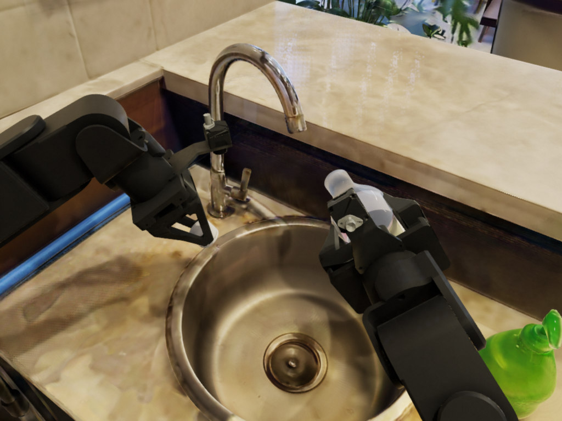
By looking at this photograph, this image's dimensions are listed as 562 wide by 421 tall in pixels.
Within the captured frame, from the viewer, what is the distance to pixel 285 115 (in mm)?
518

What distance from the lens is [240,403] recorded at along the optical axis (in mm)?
679

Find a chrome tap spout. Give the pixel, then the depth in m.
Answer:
[266, 67], 0.508 m

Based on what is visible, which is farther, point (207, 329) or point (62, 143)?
point (207, 329)

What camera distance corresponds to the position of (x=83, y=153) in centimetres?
39.5

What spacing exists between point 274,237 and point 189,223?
263mm

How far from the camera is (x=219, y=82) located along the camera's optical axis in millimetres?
604

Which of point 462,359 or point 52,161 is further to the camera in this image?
point 52,161

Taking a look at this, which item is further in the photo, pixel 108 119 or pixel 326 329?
pixel 326 329

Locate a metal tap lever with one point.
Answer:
(240, 195)

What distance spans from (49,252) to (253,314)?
36.5cm

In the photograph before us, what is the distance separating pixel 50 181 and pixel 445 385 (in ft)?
1.261

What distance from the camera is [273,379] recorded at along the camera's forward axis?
2.343 feet

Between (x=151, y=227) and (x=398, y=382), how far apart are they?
29.2cm

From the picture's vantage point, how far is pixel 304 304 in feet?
2.703

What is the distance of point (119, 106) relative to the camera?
1.441ft

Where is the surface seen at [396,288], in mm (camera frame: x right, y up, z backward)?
(92, -62, -337)

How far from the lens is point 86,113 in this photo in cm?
38.9

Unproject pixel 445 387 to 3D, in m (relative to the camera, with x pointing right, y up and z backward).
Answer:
(0.114, -0.122, -0.292)

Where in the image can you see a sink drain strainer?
(294, 355)

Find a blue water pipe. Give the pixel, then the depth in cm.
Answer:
[32,264], 65.0 cm
